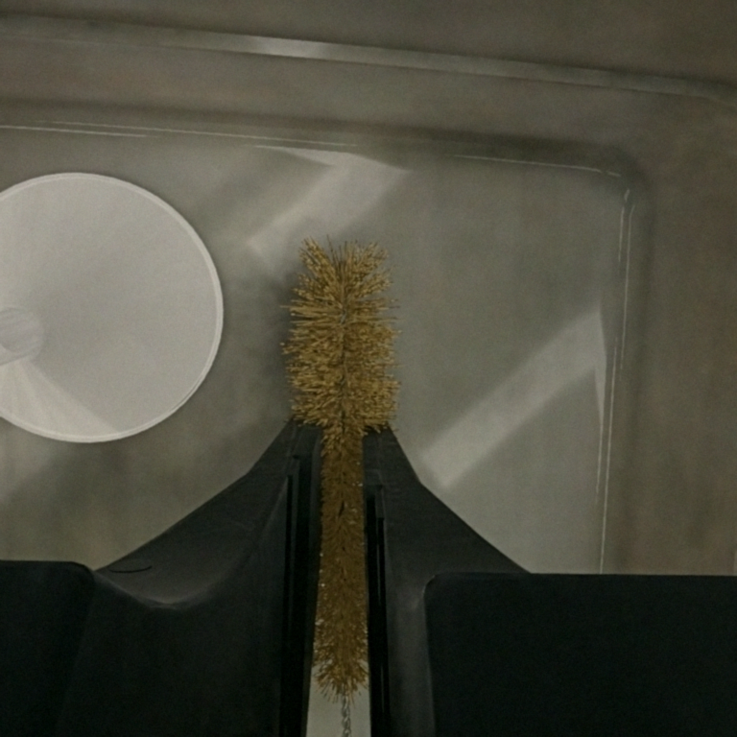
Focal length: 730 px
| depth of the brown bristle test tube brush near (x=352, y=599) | 0.146 metres |
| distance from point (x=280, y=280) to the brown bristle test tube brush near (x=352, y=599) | 0.070 metres |
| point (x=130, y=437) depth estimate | 0.164 metres |
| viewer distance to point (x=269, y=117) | 0.156 metres |
